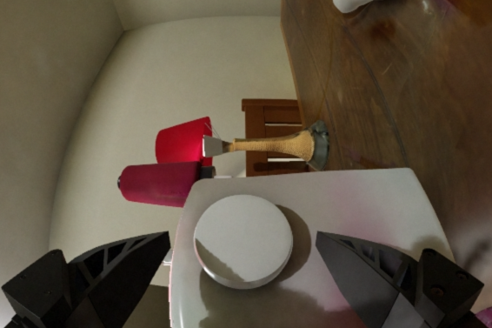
Operator: What is the depth gap between the gripper fingertips and the rope wrapped lamp located at x=169, y=147, along the approach direction only? Don't use digits.
Robot: Four hundred four millimetres.
Operator: How much do the fingers need to go left or right to get in line with the rope wrapped lamp located at x=169, y=147? Don't use digits.
Robot: One hundred eighty-seven millimetres left.
Operator: Tell me if pixel x=344, y=10 is further right than the fingers. Yes or no?
Robot: Yes.
Operator: Where's pixel x=160, y=174 relative to you, gripper frame, all three ways? Don't use digits.
Robot: Eighty-four millimetres left, twenty-seven millimetres up, ninety-three millimetres forward.
